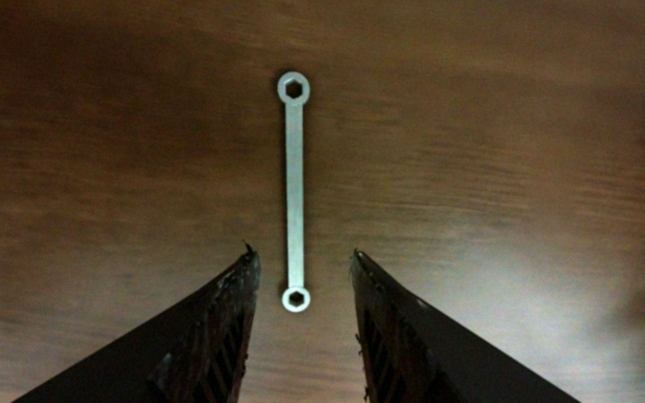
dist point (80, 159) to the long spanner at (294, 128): 147 mm
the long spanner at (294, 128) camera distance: 145 mm
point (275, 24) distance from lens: 141 mm
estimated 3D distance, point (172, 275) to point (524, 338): 298 mm
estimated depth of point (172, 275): 160 mm
